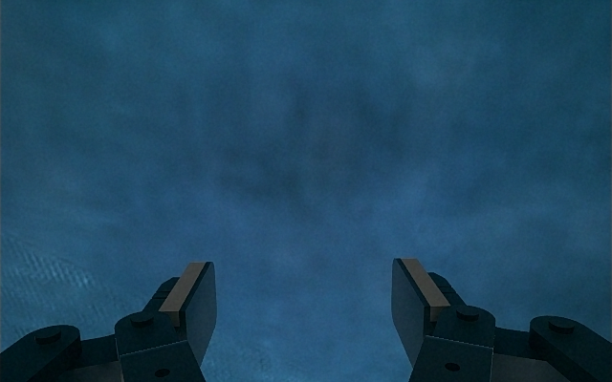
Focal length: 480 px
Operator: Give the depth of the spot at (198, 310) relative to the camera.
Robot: 129 mm
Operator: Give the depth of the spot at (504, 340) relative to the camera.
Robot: 107 mm
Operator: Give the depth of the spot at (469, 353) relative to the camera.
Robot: 84 mm
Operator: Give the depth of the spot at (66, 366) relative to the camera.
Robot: 98 mm
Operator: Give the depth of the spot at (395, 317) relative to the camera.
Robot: 150 mm
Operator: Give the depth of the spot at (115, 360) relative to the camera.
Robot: 101 mm
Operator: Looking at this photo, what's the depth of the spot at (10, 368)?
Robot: 90 mm
